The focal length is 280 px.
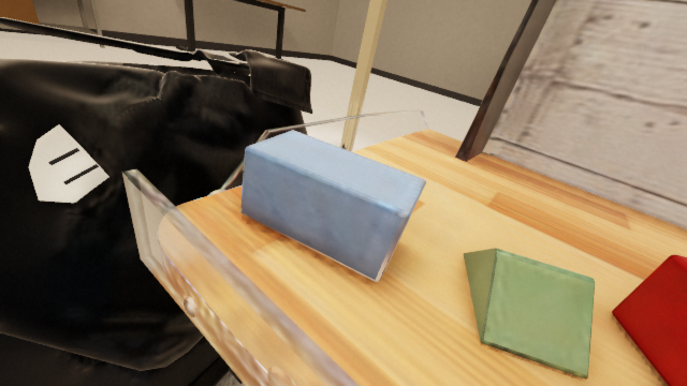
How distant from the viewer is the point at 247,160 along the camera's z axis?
0.311 feet

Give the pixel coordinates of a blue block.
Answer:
(330,181)

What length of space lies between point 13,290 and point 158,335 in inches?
6.19

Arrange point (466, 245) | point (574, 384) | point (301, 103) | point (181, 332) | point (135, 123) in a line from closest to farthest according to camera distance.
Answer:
point (574, 384)
point (466, 245)
point (135, 123)
point (301, 103)
point (181, 332)

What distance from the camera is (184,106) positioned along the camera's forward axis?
0.726ft

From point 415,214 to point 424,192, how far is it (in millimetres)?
28

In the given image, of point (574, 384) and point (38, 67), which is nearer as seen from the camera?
point (574, 384)

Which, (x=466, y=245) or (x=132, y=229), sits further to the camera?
(x=132, y=229)

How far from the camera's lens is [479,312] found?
0.282 ft

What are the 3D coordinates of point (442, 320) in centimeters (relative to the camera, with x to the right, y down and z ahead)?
(3.0, 3.9, 8.5)

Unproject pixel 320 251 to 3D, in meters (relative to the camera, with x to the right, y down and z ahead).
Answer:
(-0.008, 0.020, 0.097)

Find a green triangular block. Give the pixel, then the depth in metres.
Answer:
[517, 318], 0.081 metres

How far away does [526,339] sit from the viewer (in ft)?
0.261

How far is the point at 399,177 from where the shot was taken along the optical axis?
3.81 inches

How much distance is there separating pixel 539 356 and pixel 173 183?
0.258 metres

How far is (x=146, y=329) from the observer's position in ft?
0.946

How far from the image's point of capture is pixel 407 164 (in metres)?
0.189

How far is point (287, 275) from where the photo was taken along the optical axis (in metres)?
0.088

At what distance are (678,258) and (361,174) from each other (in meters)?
0.101
